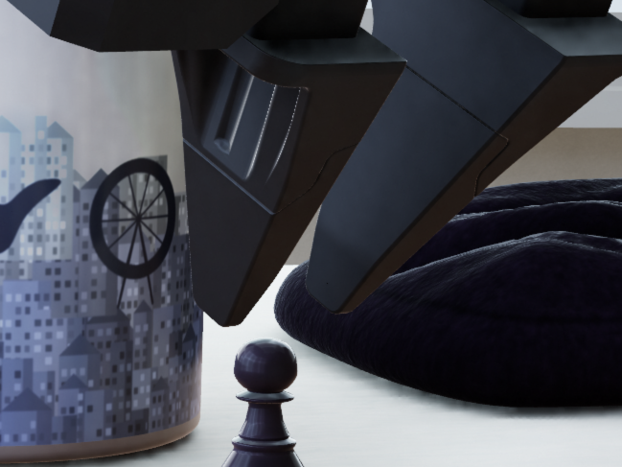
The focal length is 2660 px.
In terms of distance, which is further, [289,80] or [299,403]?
[299,403]

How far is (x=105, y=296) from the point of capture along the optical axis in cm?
54.4

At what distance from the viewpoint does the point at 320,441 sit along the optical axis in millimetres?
579

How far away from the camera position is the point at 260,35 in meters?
0.437

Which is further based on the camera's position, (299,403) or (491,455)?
(299,403)

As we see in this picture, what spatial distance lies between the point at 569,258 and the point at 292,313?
0.093m

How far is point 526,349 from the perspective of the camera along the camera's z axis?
0.617 m

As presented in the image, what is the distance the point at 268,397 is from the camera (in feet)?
1.677

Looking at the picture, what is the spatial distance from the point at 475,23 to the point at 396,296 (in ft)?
0.573

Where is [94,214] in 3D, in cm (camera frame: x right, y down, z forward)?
(-4.4, -0.4, 54.0)

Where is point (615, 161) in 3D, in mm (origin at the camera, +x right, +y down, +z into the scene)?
(260, -61, 2270)

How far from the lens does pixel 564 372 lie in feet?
2.021

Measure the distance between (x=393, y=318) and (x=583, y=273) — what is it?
0.158ft

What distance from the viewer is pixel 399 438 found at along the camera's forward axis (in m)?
0.584

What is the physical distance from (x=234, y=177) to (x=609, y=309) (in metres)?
0.177

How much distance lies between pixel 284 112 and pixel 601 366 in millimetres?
185

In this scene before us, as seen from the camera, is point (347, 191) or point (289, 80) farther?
point (347, 191)

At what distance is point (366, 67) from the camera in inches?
17.47

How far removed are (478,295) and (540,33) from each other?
15.8cm

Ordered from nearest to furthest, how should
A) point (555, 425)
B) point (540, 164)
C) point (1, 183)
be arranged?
1. point (1, 183)
2. point (555, 425)
3. point (540, 164)

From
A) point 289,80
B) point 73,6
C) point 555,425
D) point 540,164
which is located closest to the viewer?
point 73,6

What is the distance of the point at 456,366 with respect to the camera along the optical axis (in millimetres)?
622

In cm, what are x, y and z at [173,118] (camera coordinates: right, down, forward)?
(-2.9, -2.4, 55.4)
